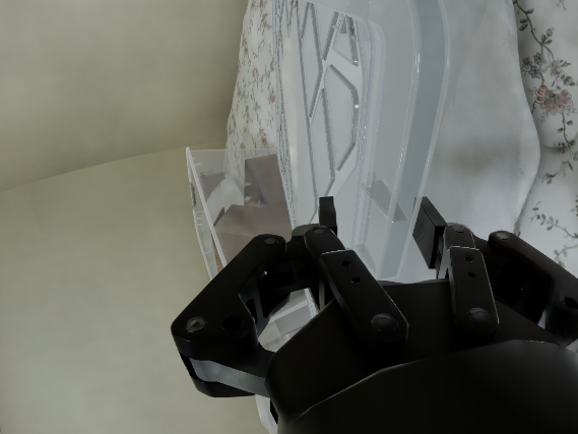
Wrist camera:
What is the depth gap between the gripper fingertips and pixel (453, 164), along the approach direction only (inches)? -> 4.4 in
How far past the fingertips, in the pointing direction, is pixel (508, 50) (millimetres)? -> 110 mm
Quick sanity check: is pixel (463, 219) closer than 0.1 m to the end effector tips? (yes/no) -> no
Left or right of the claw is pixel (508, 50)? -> right
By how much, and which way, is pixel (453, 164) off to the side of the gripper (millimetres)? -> right 89 mm
